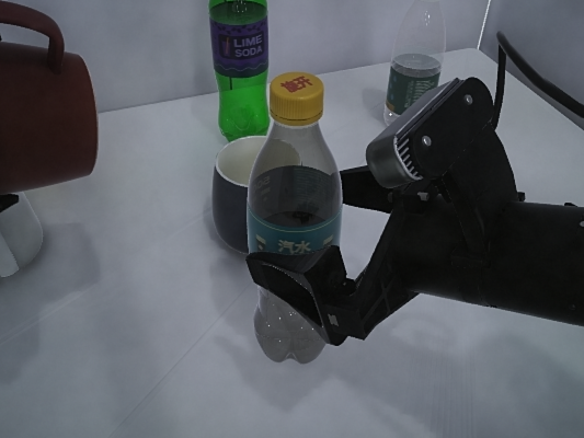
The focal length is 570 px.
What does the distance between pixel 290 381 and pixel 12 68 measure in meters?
0.30

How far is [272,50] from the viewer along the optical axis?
77.3 centimetres

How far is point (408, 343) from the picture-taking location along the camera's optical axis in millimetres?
483

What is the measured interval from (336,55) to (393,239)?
562 mm

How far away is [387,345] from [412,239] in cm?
20.1

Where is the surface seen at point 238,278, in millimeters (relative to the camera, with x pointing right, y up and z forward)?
(-50, -56, 534)

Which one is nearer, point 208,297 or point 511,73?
point 208,297

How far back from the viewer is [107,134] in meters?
0.70

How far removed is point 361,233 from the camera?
22.81 inches

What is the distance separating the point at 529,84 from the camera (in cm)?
81.8

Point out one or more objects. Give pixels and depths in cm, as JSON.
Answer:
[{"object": "soda bottle", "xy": [288, 202], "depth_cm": 34.1}]

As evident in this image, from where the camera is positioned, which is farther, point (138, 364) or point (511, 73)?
point (511, 73)

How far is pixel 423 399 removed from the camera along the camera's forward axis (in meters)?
0.45

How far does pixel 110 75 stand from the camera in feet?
2.35

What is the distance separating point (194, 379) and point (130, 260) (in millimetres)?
150

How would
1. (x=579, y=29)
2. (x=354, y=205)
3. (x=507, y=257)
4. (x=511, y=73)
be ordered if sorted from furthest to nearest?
(x=511, y=73) > (x=579, y=29) > (x=354, y=205) > (x=507, y=257)

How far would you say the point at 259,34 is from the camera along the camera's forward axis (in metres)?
0.59

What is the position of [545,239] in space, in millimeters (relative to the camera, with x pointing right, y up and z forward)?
(116, -9, 267)
